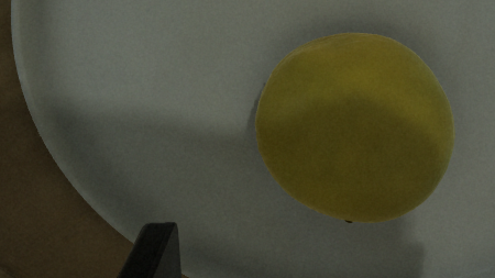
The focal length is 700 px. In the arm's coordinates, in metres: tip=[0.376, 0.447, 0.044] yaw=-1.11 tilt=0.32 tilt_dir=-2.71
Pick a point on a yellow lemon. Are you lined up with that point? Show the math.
Yellow lemon: pixel (392, 136)
Going straight down, the gripper lands at: (360, 88)
Gap right in the picture ≈ 0.010 m
Gap up in the picture ≈ -0.013 m
Picture right, in the arm's axes = (cos(yaw), sin(yaw)) = (cos(-1.11), sin(-1.11)) = (0.445, -0.896)
Picture up, in the arm's axes = (-sin(yaw), cos(yaw)) = (0.896, 0.445)
Move = gap right × picture right + gap up × picture up = 0.010 × (0.445, -0.896) + (-0.013) × (0.896, 0.445) = (-0.007, -0.015) m
Goal = tip + move = (0.376, 0.447) + (-0.007, -0.015) = (0.369, 0.432) m
Length of the move = √((-0.007)² + (-0.015)²) = 0.017 m
Lined up (within 0.02 m)? 0.017 < 0.02, so yes
